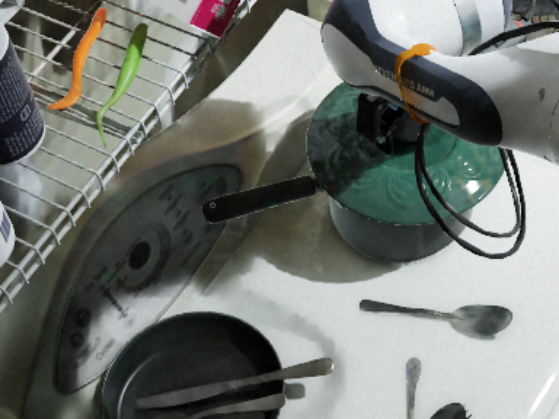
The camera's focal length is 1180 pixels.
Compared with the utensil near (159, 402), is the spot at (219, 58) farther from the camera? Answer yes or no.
Yes.
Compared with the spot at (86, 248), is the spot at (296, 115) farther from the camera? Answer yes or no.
Yes.
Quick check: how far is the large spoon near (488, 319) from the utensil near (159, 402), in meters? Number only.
0.39
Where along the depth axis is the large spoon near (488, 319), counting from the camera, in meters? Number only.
1.38
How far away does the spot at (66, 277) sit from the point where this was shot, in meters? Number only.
1.31
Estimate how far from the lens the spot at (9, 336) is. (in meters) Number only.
1.31
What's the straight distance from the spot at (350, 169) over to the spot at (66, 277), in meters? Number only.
0.35
